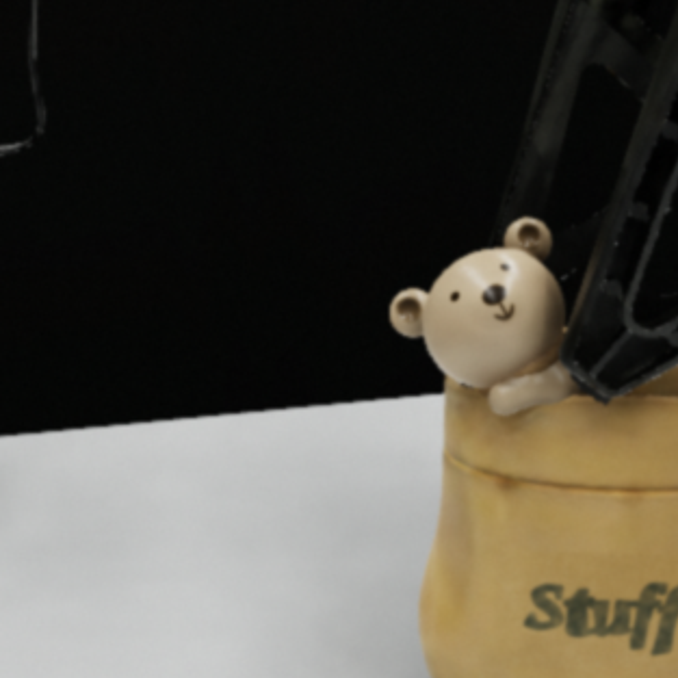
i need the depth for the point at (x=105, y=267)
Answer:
1828 millimetres.
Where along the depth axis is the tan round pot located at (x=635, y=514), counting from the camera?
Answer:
221 millimetres.
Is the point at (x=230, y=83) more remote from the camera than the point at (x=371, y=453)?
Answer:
Yes.
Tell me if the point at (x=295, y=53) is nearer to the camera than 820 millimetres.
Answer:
No.
